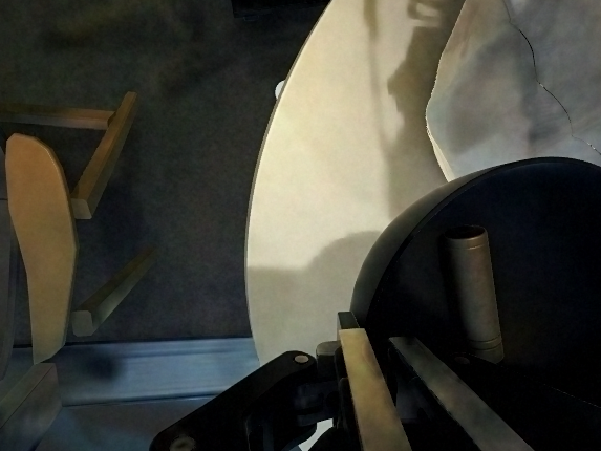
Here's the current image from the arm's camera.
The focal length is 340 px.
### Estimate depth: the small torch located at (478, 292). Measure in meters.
The depth is 0.200 m.

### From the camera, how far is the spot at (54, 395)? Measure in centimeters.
Somewhere near 105.4 cm.

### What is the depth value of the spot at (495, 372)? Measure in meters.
Estimated at 0.110 m.

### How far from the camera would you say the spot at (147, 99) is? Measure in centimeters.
I'd estimate 99.4 cm.

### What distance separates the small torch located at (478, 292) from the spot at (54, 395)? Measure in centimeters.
Straight line: 133.1 cm.

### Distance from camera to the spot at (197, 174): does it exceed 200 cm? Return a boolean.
False

